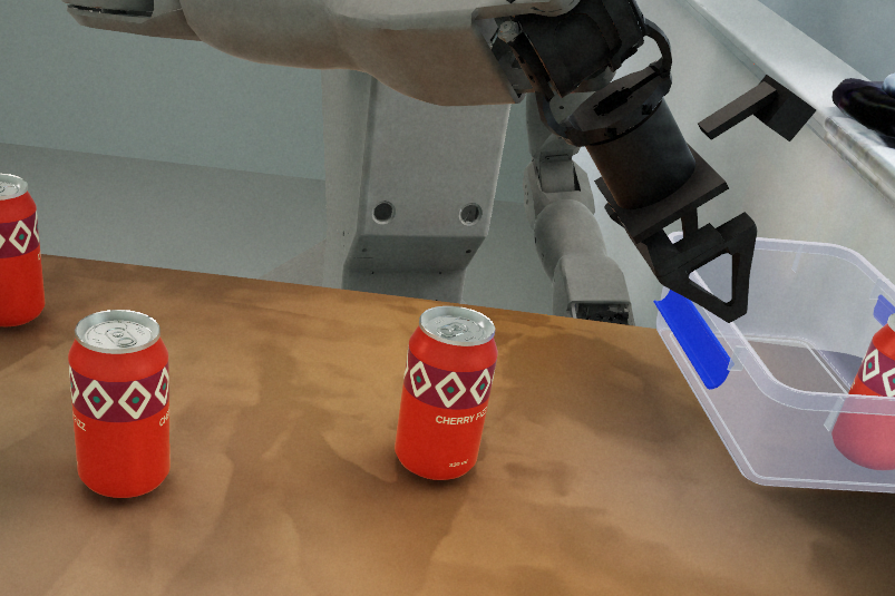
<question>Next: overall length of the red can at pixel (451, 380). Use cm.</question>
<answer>13.0</answer>
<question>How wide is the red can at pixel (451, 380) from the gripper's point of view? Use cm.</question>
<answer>6.4</answer>
